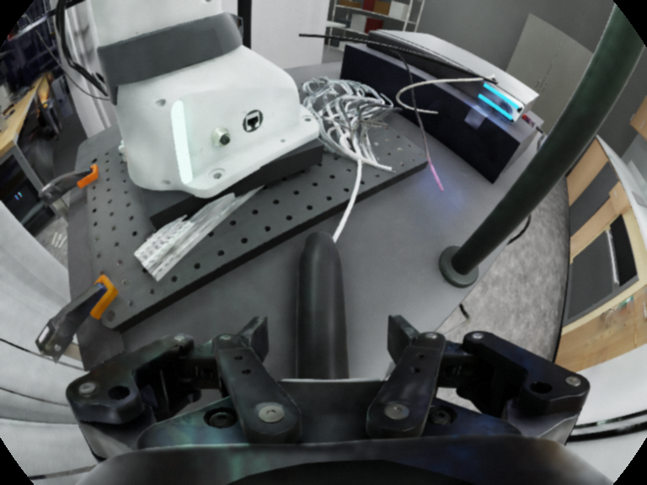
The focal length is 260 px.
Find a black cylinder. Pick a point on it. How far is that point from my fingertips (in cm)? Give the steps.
Where the fingertips would meet: at (327, 331), depth: about 14.3 cm
Black cylinder: at (318, 338), depth: about 17.3 cm
Forward = object depth - fingertip depth = 17.3 - 14.3 = 3.0 cm
Right of the fingertips: about -0.5 cm
Down from the fingertips: about 1.6 cm
Distance = sqrt(forward^2 + right^2 + down^2) = sqrt(3.0^2 + (-0.5)^2 + 1.6^2) = 3.4 cm
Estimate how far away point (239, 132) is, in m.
0.22
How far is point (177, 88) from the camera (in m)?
0.15
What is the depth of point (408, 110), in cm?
42.8
